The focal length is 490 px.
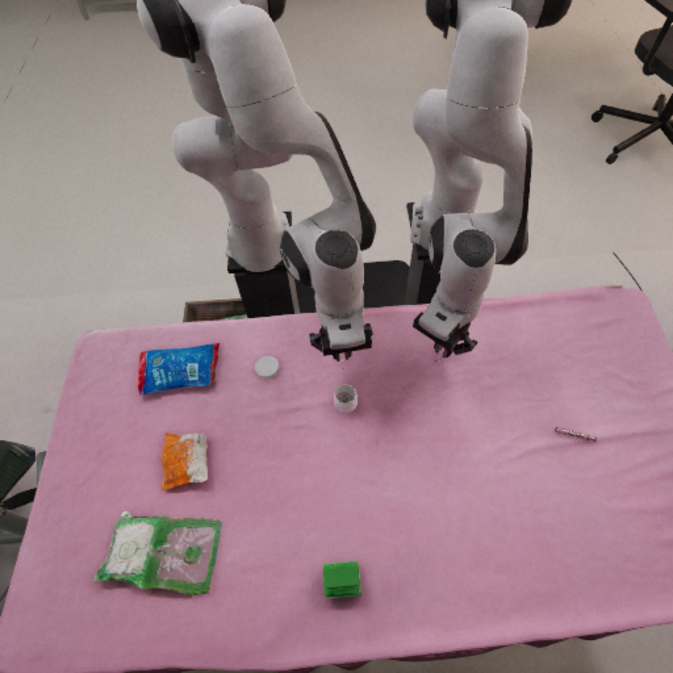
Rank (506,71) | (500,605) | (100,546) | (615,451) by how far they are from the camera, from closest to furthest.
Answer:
(506,71) → (500,605) → (100,546) → (615,451)

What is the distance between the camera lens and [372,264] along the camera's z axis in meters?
2.016

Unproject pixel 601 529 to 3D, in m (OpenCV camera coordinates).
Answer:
(0.495, 0.360, 0.908)

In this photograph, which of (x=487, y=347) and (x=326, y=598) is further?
(x=487, y=347)

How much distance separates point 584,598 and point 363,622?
0.387 meters

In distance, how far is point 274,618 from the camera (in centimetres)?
84.8

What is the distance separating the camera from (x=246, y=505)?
95.4 cm

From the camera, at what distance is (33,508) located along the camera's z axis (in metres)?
0.966

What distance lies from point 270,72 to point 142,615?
910 mm

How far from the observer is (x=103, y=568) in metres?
0.879

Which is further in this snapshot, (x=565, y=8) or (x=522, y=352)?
(x=522, y=352)

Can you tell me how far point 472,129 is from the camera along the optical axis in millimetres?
733

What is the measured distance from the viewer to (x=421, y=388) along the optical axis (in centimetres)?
108.0

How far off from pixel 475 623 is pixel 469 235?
66.2 cm

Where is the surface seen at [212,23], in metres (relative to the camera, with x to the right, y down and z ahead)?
(-0.168, -0.425, 0.659)

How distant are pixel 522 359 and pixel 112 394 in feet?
3.064

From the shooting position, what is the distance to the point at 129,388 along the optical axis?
110.5cm
